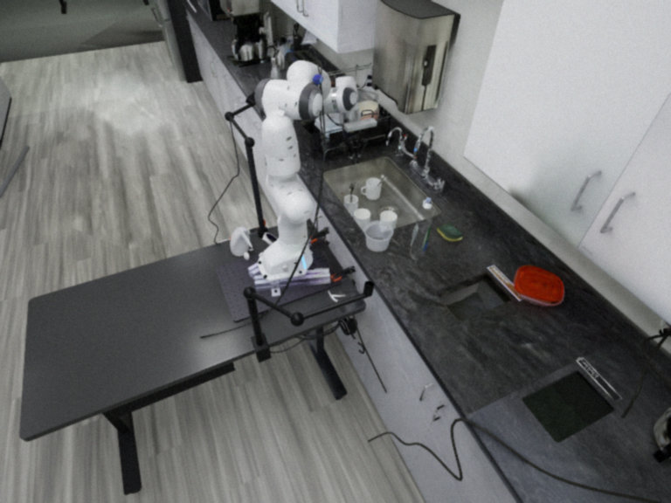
- The clear plastic tub at pixel (380, 237) — depth (m)? Round it.
- The z-distance from the camera to the clear plastic tub at pixel (380, 237) is 1.7 meters.
- Which sits in front relative to the camera, the surface at (545, 65) or the surface at (462, 437)?
- Of the two, the surface at (545, 65) and the surface at (462, 437), the one nearest the camera is the surface at (545, 65).
- Tell me how far into the scene the surface at (432, 49) sits, measured from the camera. (in m) Round it.
- The camera is separated from the surface at (432, 49) by 1.6 meters.
